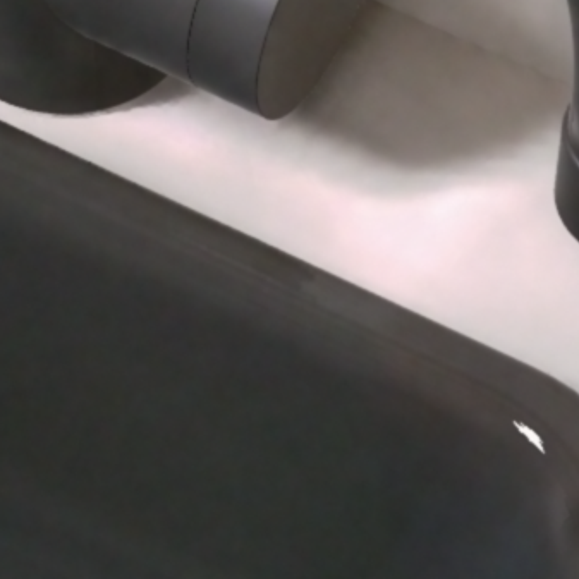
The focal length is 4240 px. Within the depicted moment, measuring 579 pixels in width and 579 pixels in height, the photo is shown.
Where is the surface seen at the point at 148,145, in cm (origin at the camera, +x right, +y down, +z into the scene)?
(-2.0, -2.0, 59.6)

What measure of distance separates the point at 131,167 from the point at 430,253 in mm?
44

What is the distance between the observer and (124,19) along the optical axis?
574mm

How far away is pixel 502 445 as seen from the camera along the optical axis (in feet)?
1.842

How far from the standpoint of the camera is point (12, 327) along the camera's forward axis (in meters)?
0.597

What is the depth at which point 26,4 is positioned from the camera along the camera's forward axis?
582mm

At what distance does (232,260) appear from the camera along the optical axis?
575 mm

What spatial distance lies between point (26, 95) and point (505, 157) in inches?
2.68

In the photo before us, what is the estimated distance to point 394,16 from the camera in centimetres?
61.2

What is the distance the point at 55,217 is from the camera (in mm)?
583

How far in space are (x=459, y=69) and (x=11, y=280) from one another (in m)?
0.071

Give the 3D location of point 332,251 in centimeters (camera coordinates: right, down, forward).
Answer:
(0.6, -0.5, 58.4)

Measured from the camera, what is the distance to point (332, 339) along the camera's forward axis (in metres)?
0.569

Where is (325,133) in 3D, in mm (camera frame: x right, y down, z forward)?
(5, -22, 598)

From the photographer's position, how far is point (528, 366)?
1.856 ft
